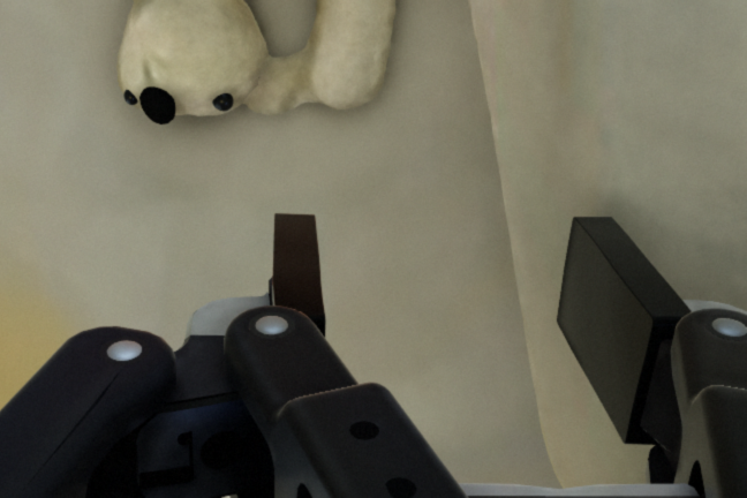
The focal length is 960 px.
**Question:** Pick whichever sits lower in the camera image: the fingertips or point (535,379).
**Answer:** Point (535,379)

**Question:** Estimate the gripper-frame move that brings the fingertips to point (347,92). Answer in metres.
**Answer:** left: 0.001, down: 0.019, forward: 0.178

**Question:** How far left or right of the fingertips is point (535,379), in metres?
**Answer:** right: 0.041

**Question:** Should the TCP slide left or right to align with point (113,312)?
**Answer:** left

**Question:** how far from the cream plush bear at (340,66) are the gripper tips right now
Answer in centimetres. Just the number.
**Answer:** 17.9

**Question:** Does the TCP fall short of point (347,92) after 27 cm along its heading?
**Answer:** No

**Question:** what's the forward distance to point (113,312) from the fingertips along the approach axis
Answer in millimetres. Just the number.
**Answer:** 187

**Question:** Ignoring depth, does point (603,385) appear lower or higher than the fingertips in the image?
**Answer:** Lower

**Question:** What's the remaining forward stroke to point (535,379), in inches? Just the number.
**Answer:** 2.5

